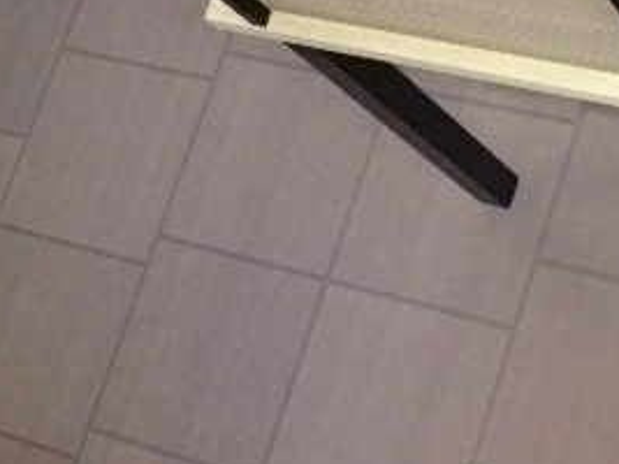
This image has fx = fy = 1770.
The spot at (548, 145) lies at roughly 2.49 m from the camera.
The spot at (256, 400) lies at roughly 2.58 m from the camera.
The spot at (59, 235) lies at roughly 2.82 m from the camera.
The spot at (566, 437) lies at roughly 2.36 m from the camera.
